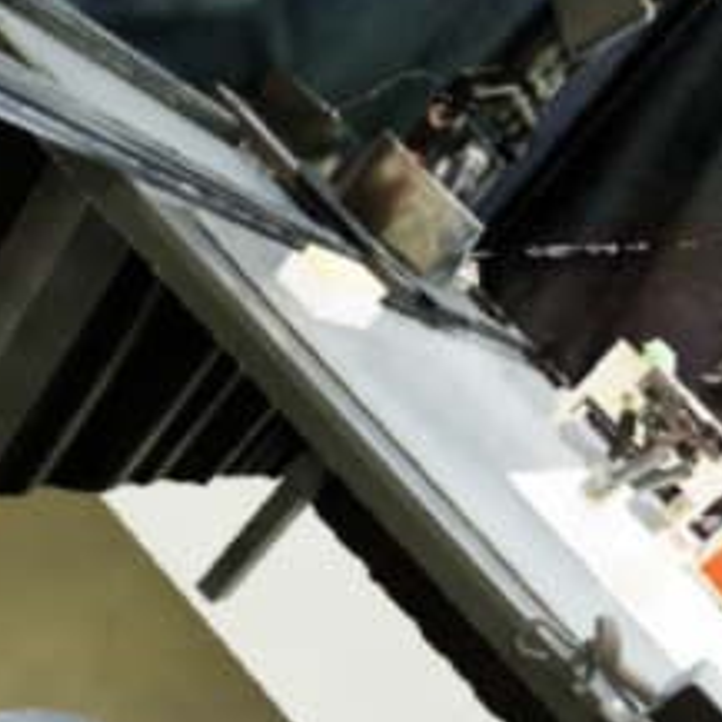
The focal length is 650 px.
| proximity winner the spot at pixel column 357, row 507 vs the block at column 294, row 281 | block at column 294, row 281 |
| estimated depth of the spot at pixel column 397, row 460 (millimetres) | 355 |
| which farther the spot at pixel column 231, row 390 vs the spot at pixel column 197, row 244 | spot at pixel column 231, row 390 |
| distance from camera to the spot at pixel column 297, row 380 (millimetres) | 376 |
